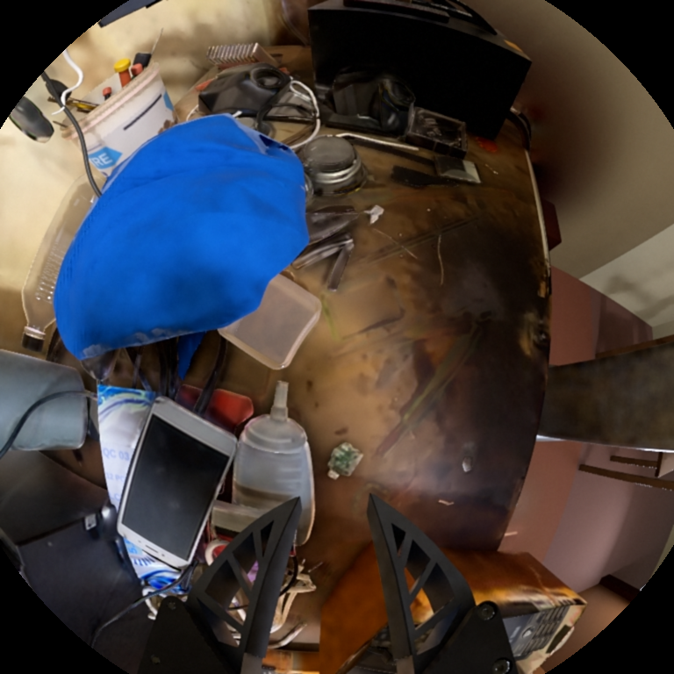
1. how far r the fingers from the black rectangular box at (458, 72)
a) 199 millimeters b) 97 millimeters c) 406 millimeters d) 47 millimeters
c
2. fingertips to the white smartphone under 360 millimeters?
a) Yes b) No
a
3. What lateral offset separates the blue cloth at (170, 262) from the gripper's fingertips?
a) right 76 millimeters b) left 76 millimeters
b
